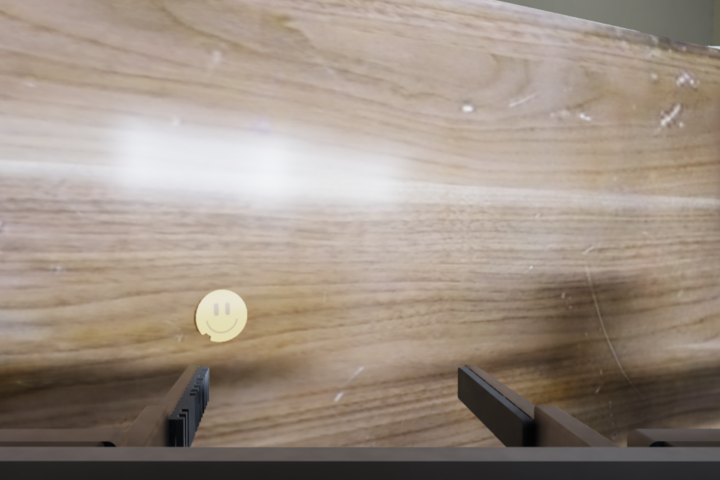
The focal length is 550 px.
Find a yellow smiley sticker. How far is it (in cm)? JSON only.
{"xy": [216, 309], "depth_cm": 26.4}
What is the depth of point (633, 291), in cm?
37.7
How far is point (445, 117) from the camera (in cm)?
31.2
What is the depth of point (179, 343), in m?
0.26
